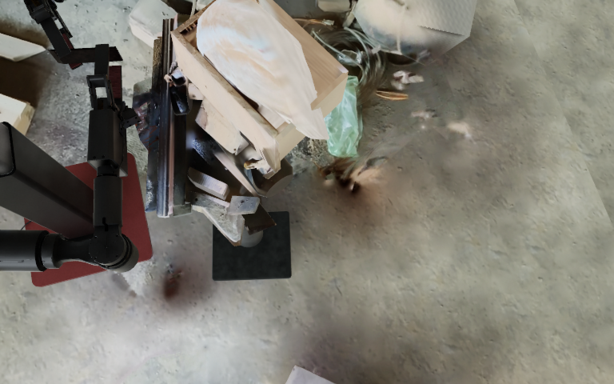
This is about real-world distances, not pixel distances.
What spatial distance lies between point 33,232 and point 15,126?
57.78 inches

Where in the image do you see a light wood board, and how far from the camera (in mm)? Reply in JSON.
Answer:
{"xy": [21, 50], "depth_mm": 2268}

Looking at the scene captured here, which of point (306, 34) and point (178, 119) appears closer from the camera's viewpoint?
point (306, 34)

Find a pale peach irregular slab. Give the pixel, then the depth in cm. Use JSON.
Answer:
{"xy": [241, 30], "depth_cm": 82.9}

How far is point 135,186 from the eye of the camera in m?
2.115

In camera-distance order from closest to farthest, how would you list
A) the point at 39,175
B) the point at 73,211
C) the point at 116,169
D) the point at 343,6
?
the point at 116,169 → the point at 39,175 → the point at 73,211 → the point at 343,6

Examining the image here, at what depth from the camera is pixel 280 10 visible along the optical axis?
2.972ft

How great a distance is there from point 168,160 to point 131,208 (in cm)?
111.8

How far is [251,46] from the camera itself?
2.734 feet

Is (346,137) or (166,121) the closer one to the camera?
(166,121)

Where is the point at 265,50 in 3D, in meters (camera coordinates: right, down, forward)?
(-0.070, -0.235, 0.843)

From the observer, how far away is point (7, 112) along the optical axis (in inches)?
82.67

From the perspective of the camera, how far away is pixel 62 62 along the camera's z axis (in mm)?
966

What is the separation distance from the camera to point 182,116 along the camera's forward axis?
42.39 inches

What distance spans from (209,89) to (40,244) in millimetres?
392

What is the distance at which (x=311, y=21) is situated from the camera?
2.351 meters

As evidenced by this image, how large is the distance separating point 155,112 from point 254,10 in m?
0.403

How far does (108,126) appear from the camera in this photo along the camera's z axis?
0.869 metres

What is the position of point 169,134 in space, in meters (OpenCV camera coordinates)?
(-0.293, -0.121, 1.081)
